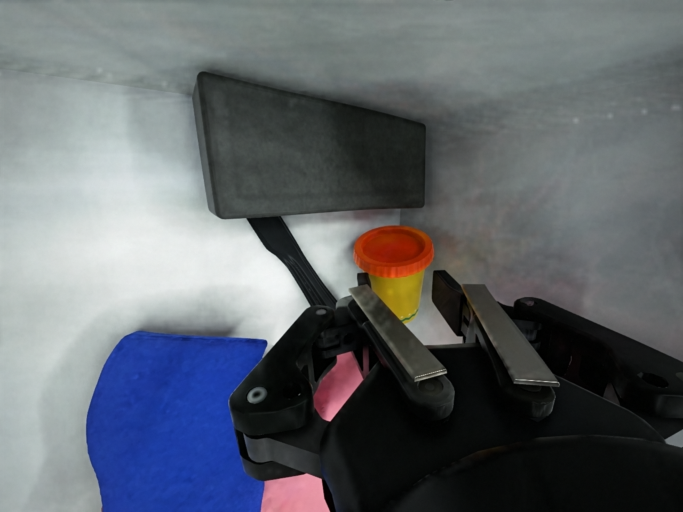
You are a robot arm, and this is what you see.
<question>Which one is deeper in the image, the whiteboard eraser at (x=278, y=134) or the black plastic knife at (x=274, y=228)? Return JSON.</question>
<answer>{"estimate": "black plastic knife"}</answer>
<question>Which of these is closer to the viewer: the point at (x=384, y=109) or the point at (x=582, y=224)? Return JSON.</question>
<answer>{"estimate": "point at (x=582, y=224)"}</answer>
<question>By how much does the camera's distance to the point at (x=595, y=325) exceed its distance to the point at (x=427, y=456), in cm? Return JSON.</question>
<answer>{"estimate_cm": 3.9}</answer>
